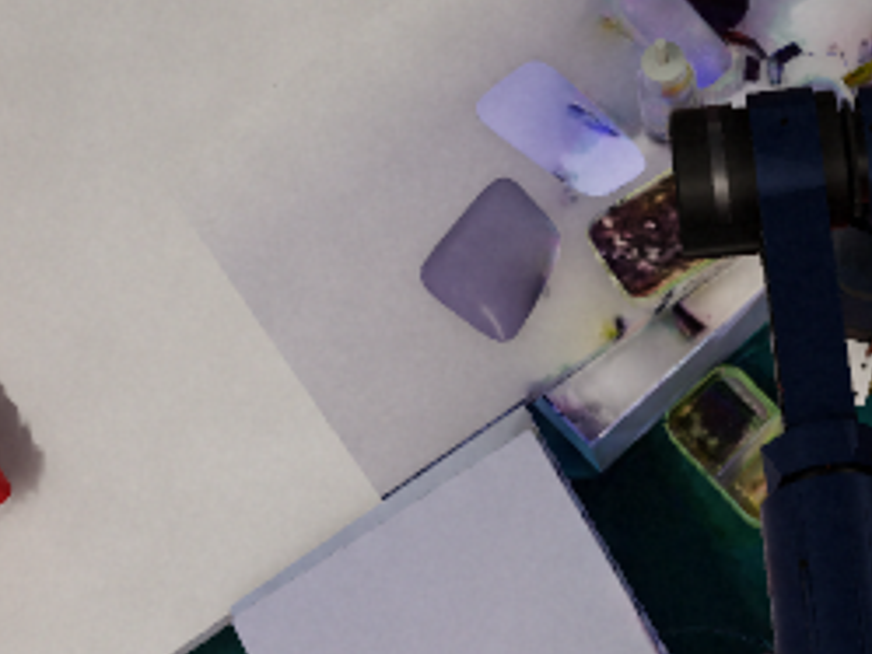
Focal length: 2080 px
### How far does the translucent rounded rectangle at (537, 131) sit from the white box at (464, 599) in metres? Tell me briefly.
Somewhere around 0.30 meters.

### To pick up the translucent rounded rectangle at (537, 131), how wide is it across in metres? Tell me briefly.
Somewhere near 0.05 meters.

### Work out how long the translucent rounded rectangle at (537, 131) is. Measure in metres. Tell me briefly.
Probably 0.10 meters.

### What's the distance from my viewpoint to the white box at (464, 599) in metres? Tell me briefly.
1.15 meters from the camera.

